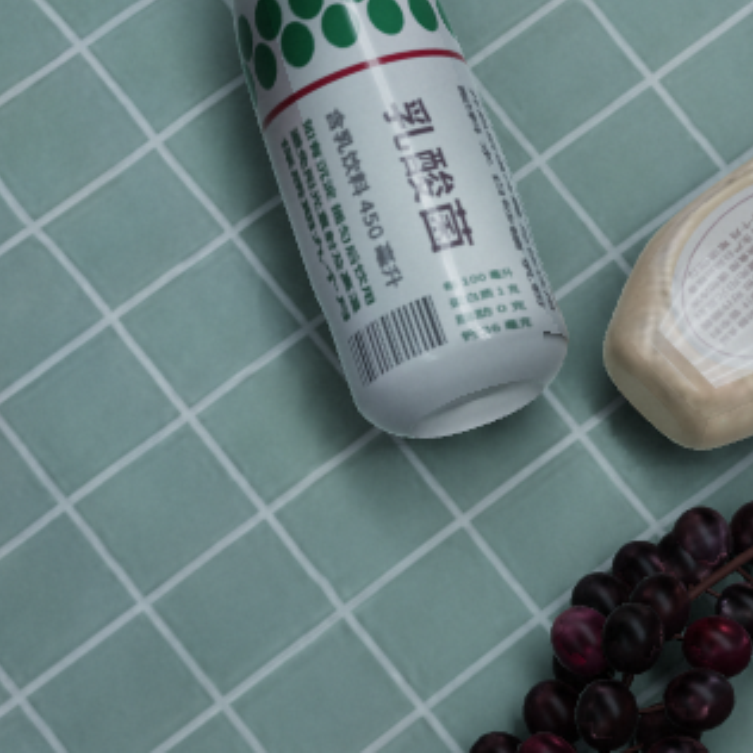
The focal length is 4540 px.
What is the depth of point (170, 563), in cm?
139.2
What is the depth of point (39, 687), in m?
1.373
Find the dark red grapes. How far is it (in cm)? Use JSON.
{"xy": [656, 589], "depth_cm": 139.0}
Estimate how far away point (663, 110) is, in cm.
147.2
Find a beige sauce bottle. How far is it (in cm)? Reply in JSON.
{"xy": [694, 315], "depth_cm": 140.5}
